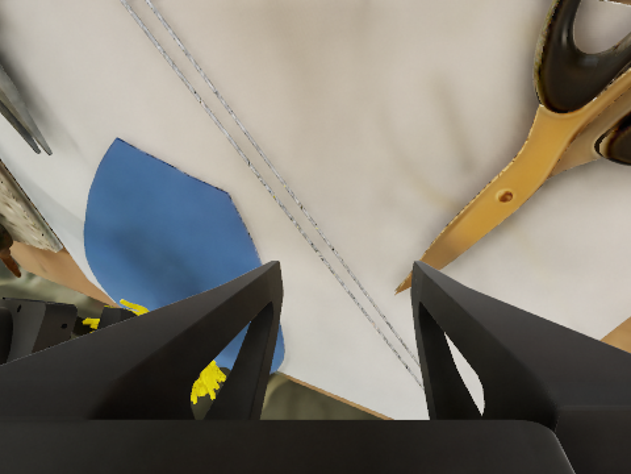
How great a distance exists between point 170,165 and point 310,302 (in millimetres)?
121

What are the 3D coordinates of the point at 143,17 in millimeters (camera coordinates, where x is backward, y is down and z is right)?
(-151, -89, -69)

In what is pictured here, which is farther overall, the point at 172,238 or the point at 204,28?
the point at 172,238

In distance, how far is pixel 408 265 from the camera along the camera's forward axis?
179 millimetres

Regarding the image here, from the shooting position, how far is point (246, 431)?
0.123 ft

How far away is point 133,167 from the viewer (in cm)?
21.9

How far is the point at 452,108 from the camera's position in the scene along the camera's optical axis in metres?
0.119

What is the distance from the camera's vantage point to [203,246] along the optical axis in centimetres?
24.6

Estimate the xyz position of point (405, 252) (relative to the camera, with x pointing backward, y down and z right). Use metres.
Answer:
(-0.173, 0.008, 0.047)

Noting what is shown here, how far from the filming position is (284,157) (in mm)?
167

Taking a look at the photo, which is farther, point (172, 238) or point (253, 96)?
point (172, 238)

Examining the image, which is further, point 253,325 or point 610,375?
point 253,325

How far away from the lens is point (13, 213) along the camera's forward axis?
32.5cm

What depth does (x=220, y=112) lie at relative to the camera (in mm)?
166

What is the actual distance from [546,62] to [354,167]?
81 millimetres

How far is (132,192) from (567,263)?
0.249 m

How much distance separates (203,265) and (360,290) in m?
0.121
